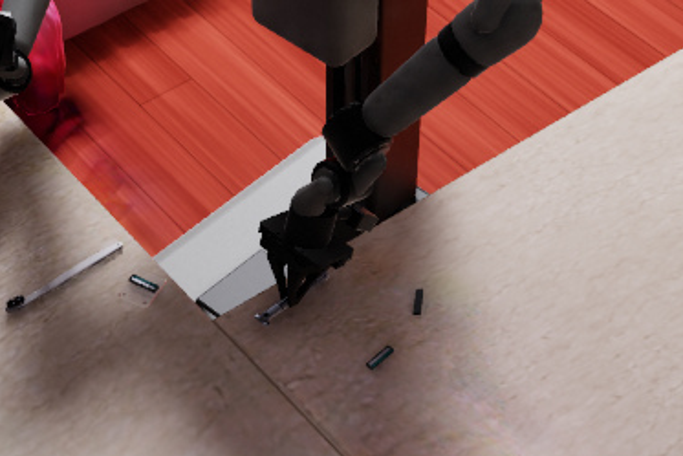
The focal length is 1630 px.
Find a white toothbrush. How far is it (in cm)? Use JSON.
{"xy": [86, 266], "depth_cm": 208.8}
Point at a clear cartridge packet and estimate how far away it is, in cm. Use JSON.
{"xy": [143, 286], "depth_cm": 205.6}
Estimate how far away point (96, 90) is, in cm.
322.9
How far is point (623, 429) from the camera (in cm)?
186.6
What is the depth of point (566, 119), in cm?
219.4
